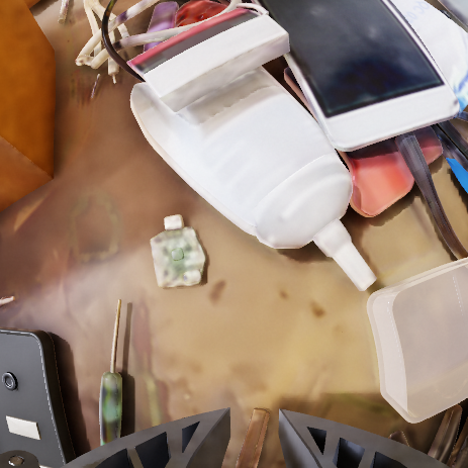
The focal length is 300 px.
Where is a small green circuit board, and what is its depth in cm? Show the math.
Position in the image: (172, 270)
Edges: (171, 215), (184, 285)
Size in the image = sqrt((184 - 171)^2 + (285 - 215)^2) = 71 px
Physical size ≈ 2.9 cm
Depth = focal length * physical size / size in the image = 300 * 2.9 / 71 = 12.3 cm
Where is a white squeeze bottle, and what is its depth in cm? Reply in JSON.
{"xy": [220, 76], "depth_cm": 10.6}
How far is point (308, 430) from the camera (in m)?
0.06
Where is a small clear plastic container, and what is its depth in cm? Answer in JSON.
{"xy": [422, 339], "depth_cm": 11.9}
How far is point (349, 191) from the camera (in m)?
0.10
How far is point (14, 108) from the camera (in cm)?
9.0
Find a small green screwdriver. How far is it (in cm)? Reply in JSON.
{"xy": [106, 409], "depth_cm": 9.8}
